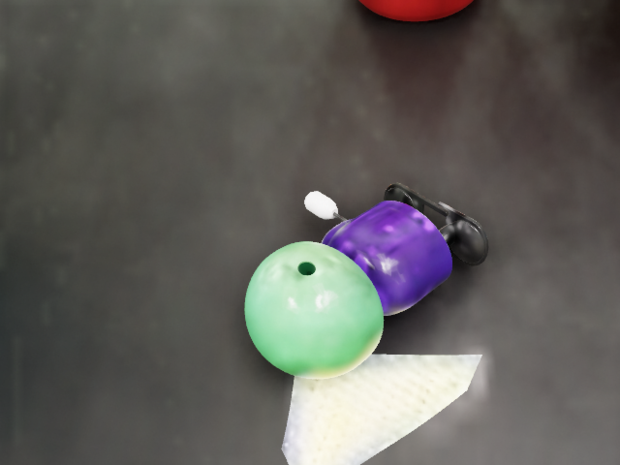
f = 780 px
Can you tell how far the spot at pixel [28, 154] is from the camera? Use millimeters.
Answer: 252
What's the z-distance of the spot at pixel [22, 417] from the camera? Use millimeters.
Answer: 196
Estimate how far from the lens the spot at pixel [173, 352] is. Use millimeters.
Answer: 203
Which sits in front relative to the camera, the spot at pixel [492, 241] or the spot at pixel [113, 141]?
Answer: spot at pixel [492, 241]
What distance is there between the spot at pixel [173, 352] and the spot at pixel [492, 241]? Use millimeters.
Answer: 91
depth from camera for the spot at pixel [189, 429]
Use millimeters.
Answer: 189
